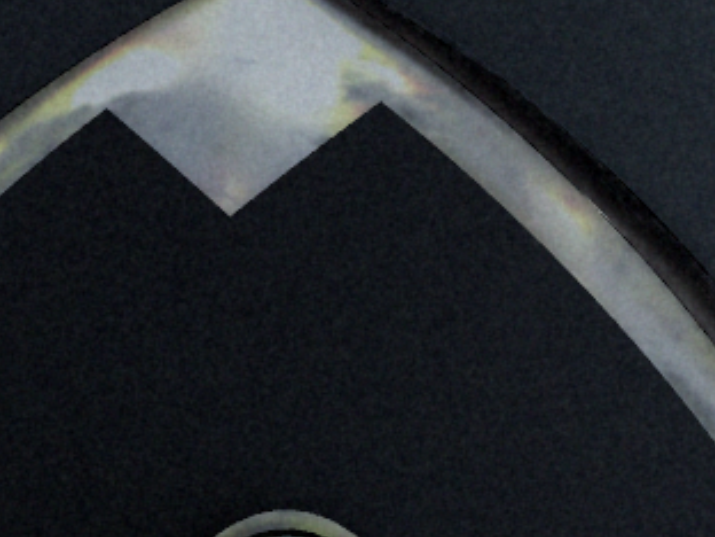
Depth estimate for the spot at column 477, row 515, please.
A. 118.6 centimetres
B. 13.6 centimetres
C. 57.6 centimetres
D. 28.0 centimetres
D
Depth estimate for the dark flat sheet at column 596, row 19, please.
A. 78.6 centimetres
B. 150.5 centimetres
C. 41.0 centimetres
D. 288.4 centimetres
C
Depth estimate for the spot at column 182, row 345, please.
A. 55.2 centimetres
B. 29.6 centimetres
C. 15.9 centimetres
B
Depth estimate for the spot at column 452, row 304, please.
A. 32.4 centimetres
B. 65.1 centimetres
A
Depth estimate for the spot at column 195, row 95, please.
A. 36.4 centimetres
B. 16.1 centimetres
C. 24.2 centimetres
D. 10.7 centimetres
A
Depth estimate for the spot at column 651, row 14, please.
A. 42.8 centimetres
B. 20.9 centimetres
A
